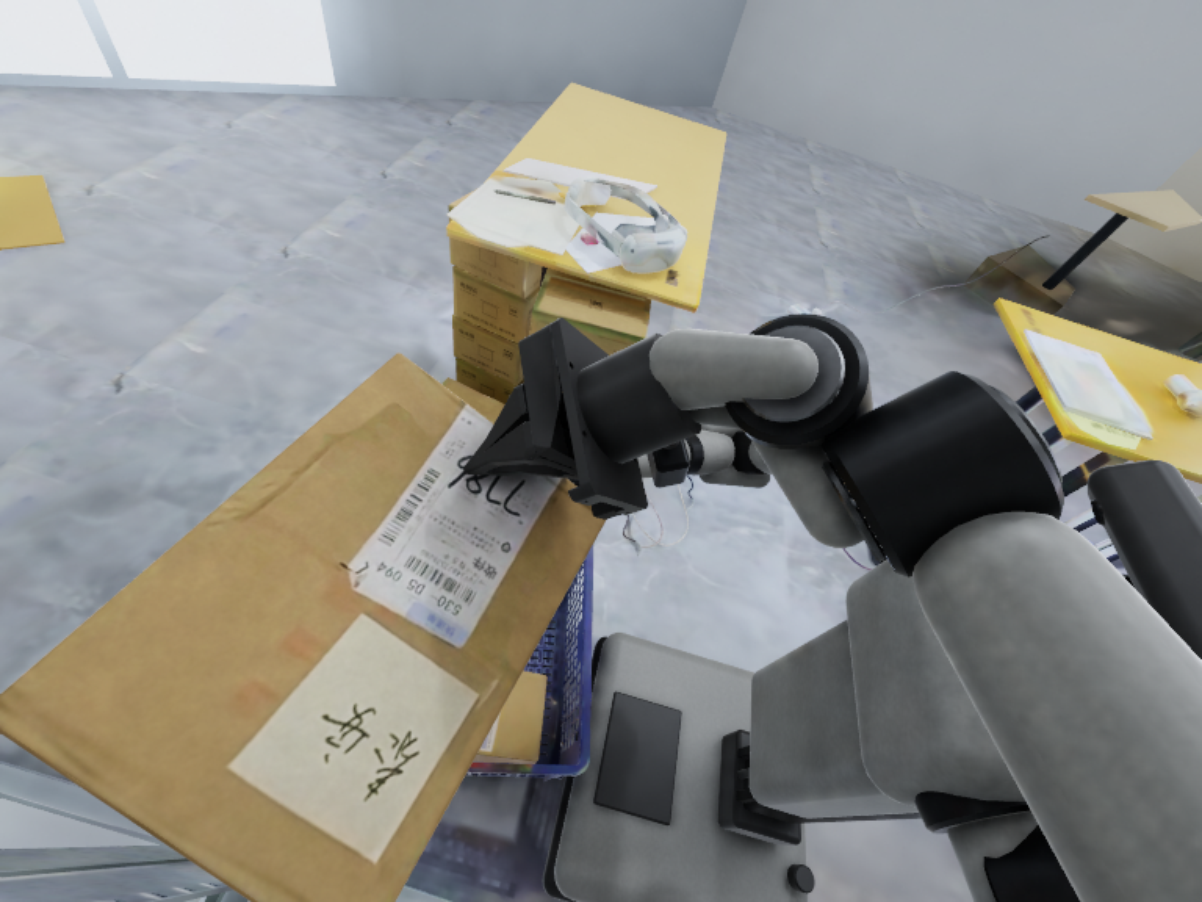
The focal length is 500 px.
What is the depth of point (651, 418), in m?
0.240
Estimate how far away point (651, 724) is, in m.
1.017
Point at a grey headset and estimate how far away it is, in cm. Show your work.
Position in the image: (667, 241)
Edge pixels: (602, 244), (649, 195)
Size in pixels = sqrt((649 - 602)^2 + (244 - 195)^2) = 68 px
Actual size ≈ 14.1 cm
Depth = focal length * actual size / size in pixels = 500 * 14.1 / 68 = 103.7 cm
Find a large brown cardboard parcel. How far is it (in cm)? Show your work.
Position in the image: (352, 600)
Edge pixels: (186, 534), (486, 735)
Size in pixels = sqrt((486 - 186)^2 + (735 - 534)^2) = 361 px
Actual size ≈ 18.5 cm
Depth = focal length * actual size / size in pixels = 500 * 18.5 / 361 = 25.6 cm
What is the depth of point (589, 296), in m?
1.070
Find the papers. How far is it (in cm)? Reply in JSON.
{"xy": [1083, 373], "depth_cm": 118.8}
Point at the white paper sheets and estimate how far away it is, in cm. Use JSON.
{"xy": [482, 205], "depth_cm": 109.2}
